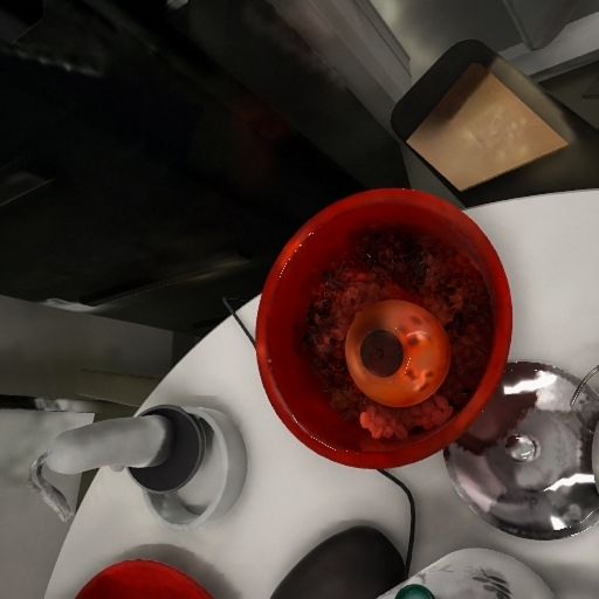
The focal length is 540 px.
(1) What's the distance from my viewpoint to the red bowl @ (272,345)?
A. 17.2 cm
B. 73.2 cm
C. 35.5 cm
Solution: C
(2) What's the distance from my viewpoint to the tomato @ (403,348)?
A. 14.3 cm
B. 29.3 cm
Solution: B
(3) What's the distance from my viewpoint to point (236,53)?
A. 66.6 cm
B. 217.7 cm
C. 120.4 cm
Solution: A
(4) What's the distance from my viewpoint to point (225,91)?
A. 107.5 cm
B. 64.9 cm
Solution: B
